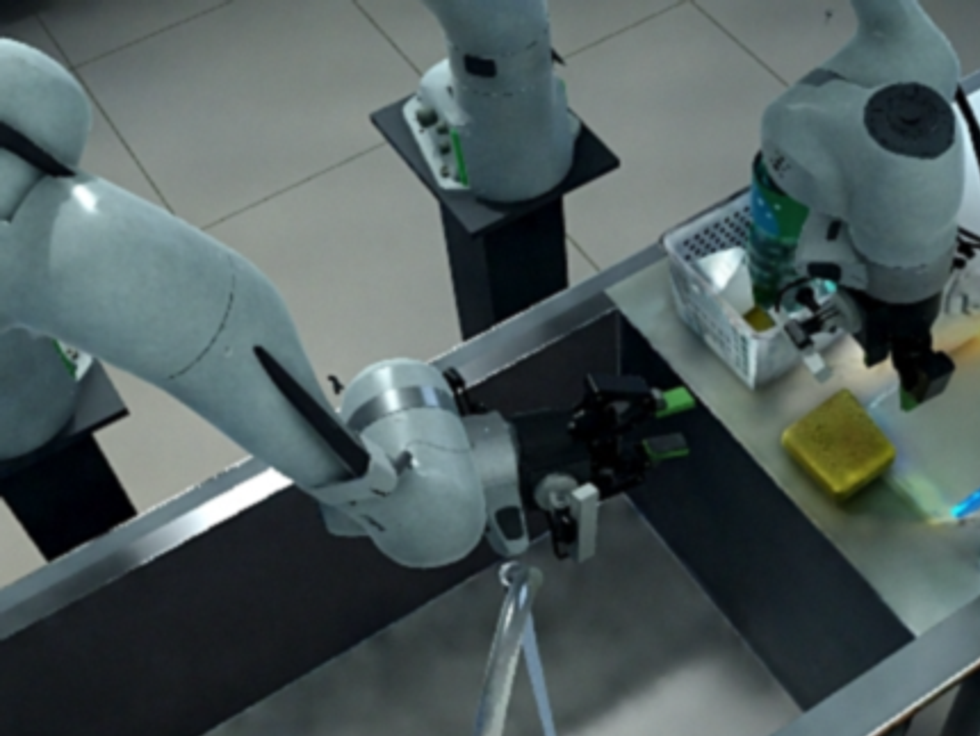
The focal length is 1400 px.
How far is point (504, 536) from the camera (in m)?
1.246
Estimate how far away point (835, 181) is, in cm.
110.8
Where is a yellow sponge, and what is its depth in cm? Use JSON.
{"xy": [826, 434], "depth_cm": 137.8}
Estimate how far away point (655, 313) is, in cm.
150.3
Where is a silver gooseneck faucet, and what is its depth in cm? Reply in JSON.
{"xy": [509, 630], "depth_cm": 92.2}
